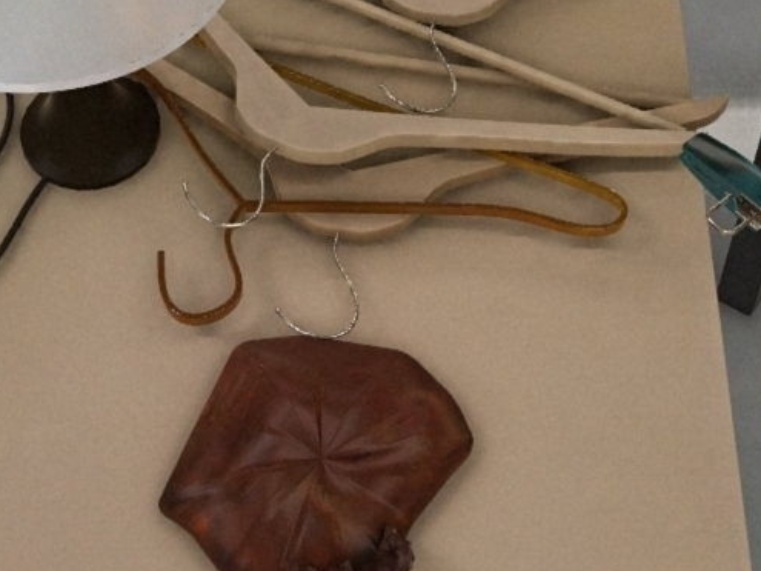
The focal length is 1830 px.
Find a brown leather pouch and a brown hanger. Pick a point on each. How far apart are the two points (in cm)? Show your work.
Brown leather pouch: at (303, 476), depth ≈ 100.5 cm
Brown hanger: at (564, 225), depth ≈ 110.8 cm
Offset across the image ≈ 20.5 cm
Depth offset = 110.8 - 100.5 = 10.3 cm
Total distance = √(offset across the image² + depth offset²) = √(20.5² + 10.3²) = 22.9 cm
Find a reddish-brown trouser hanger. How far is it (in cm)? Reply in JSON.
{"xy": [723, 165], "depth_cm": 100.3}
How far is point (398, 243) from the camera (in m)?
1.132
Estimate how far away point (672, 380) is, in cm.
107.1
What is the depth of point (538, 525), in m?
1.020
